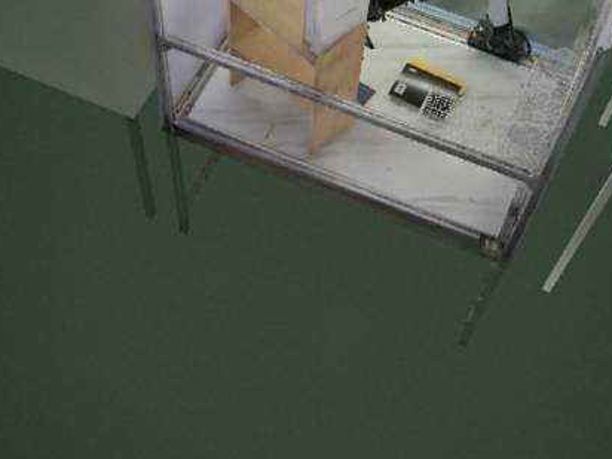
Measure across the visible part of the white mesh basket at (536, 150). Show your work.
Physical size ≈ 15.1 cm
Edges: (517, 93), (561, 112)
Size in pixels = sqrt((561 - 517)^2 + (112 - 93)^2) = 48 px
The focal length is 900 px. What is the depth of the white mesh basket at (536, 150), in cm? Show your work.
Depth = focal length * physical size / size in pixels = 900 * 15.1 / 48 = 283.1 cm
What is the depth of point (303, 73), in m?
2.848
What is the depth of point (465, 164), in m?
2.974
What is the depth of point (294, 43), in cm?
262.8
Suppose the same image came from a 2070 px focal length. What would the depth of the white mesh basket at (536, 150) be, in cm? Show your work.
Depth = focal length * physical size / size in pixels = 2070 * 15.1 / 48 = 651.2 cm
